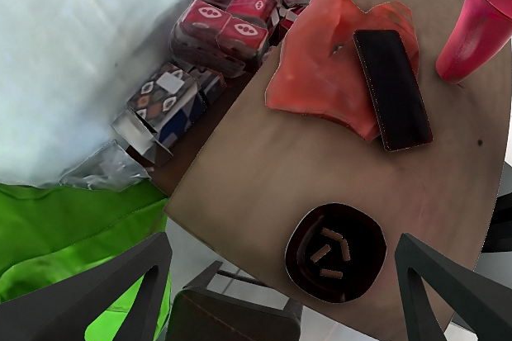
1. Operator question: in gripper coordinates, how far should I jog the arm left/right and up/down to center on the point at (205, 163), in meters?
To line the gripper up with the point at (205, 163) in its own frame, it should move 0.095 meters to the left and 0.079 meters down.
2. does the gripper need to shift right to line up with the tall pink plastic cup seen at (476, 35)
yes
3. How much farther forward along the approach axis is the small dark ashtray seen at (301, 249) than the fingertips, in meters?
Roughly 0.119 meters ahead of the tips.
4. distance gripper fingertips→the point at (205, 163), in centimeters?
24.1 centimeters, roughly.
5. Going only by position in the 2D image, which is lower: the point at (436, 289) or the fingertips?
The point at (436, 289) is lower in the 2D image.
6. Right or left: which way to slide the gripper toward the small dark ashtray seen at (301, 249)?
The answer is right.
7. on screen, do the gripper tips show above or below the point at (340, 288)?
In the image, the gripper tips are above the point at (340, 288).
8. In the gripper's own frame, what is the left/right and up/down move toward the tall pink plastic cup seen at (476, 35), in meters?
Move 0.235 meters to the right and 0.098 meters up.
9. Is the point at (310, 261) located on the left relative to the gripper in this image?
no
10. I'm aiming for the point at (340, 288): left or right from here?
The answer is right.
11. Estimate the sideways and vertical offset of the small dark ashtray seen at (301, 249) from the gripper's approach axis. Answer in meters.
In the tool frame, pointing the fingers straight at the small dark ashtray seen at (301, 249) calls for a shift of 0.022 meters to the right and 0.130 meters down.
